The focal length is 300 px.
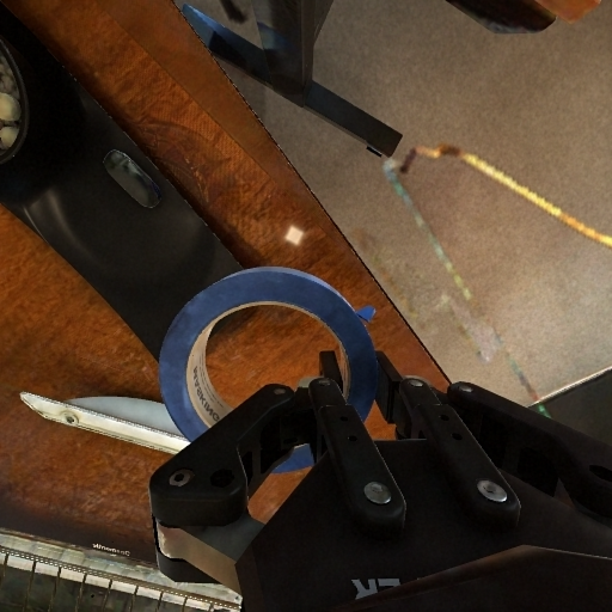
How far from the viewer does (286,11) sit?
439 millimetres

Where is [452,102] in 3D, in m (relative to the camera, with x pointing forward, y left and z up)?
(0.899, -0.432, 0.601)

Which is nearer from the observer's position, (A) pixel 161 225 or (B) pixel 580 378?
(A) pixel 161 225

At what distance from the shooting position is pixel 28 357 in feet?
0.862

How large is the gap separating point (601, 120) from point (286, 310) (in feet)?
4.142

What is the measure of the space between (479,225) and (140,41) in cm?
104.8

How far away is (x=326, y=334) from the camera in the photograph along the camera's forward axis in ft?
0.865

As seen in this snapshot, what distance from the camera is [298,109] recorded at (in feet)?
2.932

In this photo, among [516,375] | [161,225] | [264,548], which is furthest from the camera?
[516,375]

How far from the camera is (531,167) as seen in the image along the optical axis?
953 mm

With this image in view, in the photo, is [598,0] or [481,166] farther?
[481,166]

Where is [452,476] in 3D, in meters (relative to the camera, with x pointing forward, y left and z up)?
(0.074, -0.035, -0.041)

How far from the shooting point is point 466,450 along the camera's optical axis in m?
0.080

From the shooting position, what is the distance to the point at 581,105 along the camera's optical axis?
35.85 inches

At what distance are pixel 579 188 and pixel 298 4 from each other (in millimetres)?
1047

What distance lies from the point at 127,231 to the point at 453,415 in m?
0.238

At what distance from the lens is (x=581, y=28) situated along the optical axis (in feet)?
2.815
